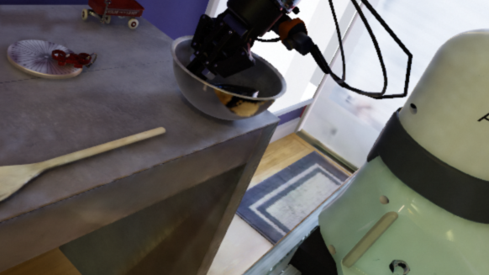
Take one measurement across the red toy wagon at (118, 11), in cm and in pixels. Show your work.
Actual size ≈ 9.7 cm
Edges: (89, 6), (141, 15)
Size in the image = √((141 - 89)² + (15 - 6)²) = 53 px
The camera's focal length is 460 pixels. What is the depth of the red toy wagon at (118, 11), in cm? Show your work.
Depth = focal length × actual size / size in the image = 460 × 9.7 / 53 = 84.2 cm
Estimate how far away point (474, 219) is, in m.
0.38
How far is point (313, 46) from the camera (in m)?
0.75
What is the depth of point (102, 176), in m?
0.55
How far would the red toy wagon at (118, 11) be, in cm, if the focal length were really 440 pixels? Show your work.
Depth = focal length × actual size / size in the image = 440 × 9.7 / 53 = 80.5 cm
